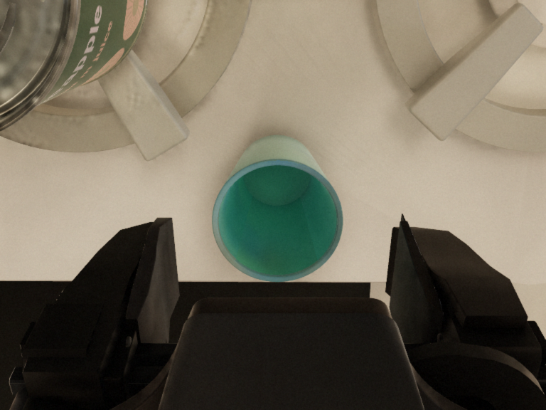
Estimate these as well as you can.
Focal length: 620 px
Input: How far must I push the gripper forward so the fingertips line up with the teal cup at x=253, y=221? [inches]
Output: 2.5 inches
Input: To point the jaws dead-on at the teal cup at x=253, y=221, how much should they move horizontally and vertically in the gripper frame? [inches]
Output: left 0.4 inches; down 1.2 inches
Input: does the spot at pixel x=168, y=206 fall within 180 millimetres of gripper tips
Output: yes
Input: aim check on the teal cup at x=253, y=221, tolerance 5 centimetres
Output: yes
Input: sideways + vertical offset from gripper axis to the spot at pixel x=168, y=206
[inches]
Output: left 1.7 inches; down 1.5 inches
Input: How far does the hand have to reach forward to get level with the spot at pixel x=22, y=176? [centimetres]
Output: 8.7 centimetres
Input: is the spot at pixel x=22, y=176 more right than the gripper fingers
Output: no
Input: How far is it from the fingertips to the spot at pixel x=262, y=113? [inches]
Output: 3.6 inches
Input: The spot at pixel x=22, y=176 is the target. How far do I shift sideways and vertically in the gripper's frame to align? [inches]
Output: left 3.9 inches; down 1.0 inches
